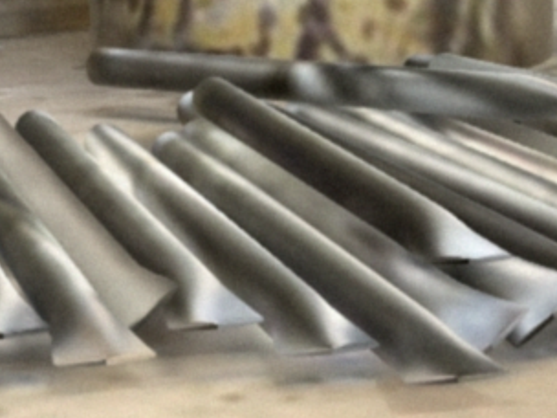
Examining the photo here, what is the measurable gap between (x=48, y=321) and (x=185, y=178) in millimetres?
124

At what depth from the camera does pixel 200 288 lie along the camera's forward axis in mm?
389

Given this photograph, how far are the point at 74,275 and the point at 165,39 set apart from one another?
286 millimetres

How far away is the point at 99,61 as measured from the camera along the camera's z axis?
0.626 meters

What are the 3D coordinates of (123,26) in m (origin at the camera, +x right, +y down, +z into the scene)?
(-0.049, -0.058, 0.685)

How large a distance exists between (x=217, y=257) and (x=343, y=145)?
0.335 feet

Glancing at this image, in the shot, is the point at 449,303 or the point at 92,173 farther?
the point at 92,173

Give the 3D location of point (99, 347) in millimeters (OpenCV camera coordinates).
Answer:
(-30, 23, 360)

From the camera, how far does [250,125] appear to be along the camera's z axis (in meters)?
0.509

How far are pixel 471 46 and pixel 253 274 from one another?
289mm

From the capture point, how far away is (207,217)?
1.437 ft

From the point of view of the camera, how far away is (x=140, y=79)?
0.615 m

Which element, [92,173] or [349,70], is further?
[349,70]

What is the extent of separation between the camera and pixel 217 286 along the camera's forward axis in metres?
0.391

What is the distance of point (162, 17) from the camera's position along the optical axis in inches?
26.38

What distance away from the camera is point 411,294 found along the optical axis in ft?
1.253

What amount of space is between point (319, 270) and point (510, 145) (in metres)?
0.116

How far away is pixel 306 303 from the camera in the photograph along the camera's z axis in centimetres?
37.4

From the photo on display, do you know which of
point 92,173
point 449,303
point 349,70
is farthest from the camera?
point 349,70

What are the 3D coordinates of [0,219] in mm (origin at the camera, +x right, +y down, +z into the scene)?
(-58, 2, 448)

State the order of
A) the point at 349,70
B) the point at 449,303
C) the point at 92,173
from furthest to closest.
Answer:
the point at 349,70
the point at 92,173
the point at 449,303

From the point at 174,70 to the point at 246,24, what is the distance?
0.059m
